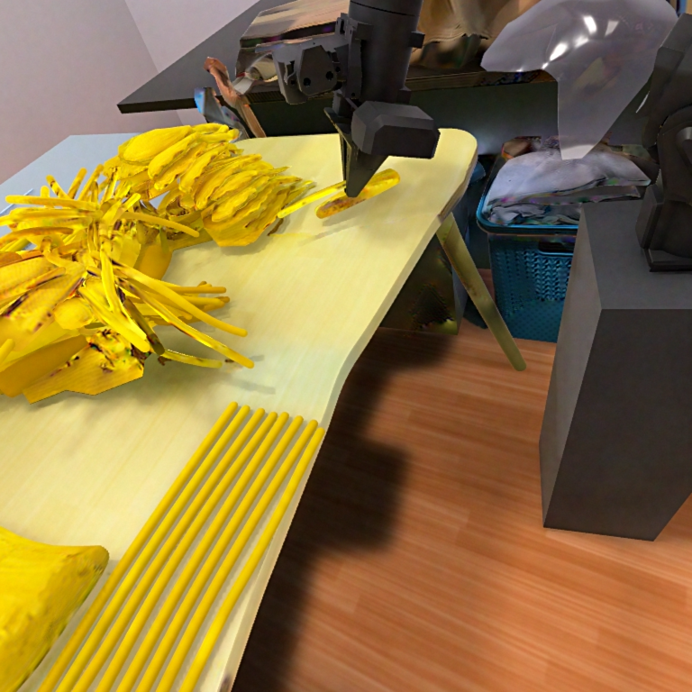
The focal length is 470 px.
How far is the thin yellow rods at (x=159, y=510) from where the picture was taken?
a. 15.7 centimeters
b. 31.0 centimeters
b.
Taking depth into account, what's the distance between the pale grey cloth at (x=540, y=168) and the thin yellow rods at (x=159, y=510)?
a. 223.8 centimeters
b. 33.6 centimeters
c. 118.9 centimeters
d. 63.2 centimeters
d.
Depth of the pale grey cloth at (x=540, y=168) from the viewer?
a. 36.4 centimeters
b. 65.2 centimeters
c. 11.3 centimeters
d. 20.3 centimeters
b.
What's the distance from my viewpoint to pixel (x=61, y=119)?
a. 159.0 centimeters
b. 74.9 centimeters
a.
